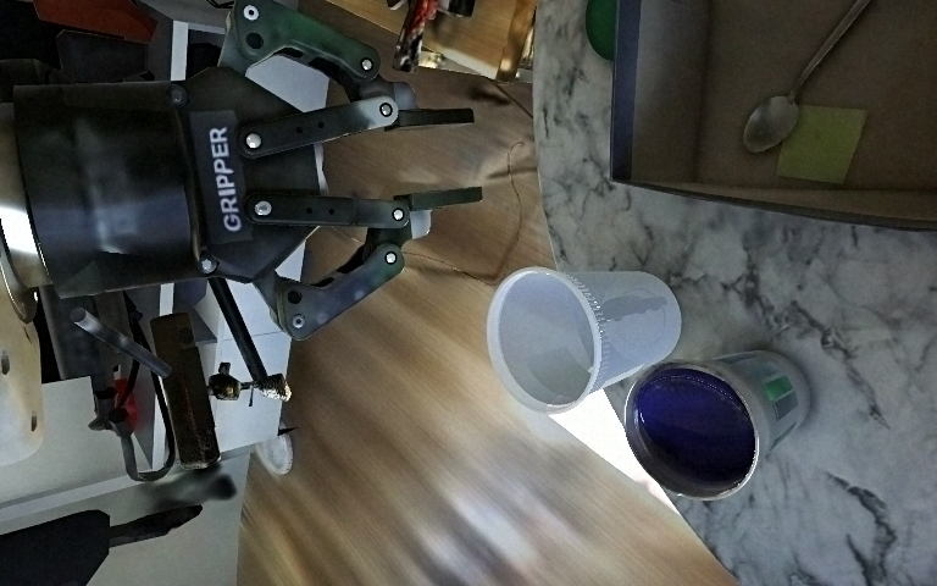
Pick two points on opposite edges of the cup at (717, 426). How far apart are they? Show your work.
Actual size ≈ 13.1 cm
Edge pixels: (625, 436), (805, 418)
Size in pixels = √((805 - 625)² + (436 - 418)²) = 181 px
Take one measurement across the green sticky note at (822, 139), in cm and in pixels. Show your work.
Actual size ≈ 5.0 cm
Edge pixels: (817, 180), (827, 107)
Size in pixels = √((827 - 817)² + (180 - 107)²) = 74 px
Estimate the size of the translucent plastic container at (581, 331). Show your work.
Actual size ≈ 16.1 cm
Edge pixels: (487, 337), (674, 346)
Size in pixels = √((674 - 487)² + (346 - 337)²) = 187 px
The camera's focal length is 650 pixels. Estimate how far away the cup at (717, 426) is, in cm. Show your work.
Depth = focal length · actual size / size in pixels = 650 · 13.1 / 181 = 47.0 cm
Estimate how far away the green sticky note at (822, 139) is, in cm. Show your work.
Depth = focal length · actual size / size in pixels = 650 · 5.0 / 74 = 43.9 cm
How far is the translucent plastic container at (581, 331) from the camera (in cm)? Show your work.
Depth = focal length · actual size / size in pixels = 650 · 16.1 / 187 = 56.0 cm
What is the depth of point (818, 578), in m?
0.500
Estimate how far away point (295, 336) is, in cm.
26.5
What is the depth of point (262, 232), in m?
0.257
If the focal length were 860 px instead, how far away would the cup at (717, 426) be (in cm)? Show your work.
Depth = focal length · actual size / size in pixels = 860 · 13.1 / 181 = 62.2 cm
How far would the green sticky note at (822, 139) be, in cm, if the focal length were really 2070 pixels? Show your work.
Depth = focal length · actual size / size in pixels = 2070 · 5.0 / 74 = 139.9 cm
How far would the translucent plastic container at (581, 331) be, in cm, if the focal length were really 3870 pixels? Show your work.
Depth = focal length · actual size / size in pixels = 3870 · 16.1 / 187 = 333.2 cm
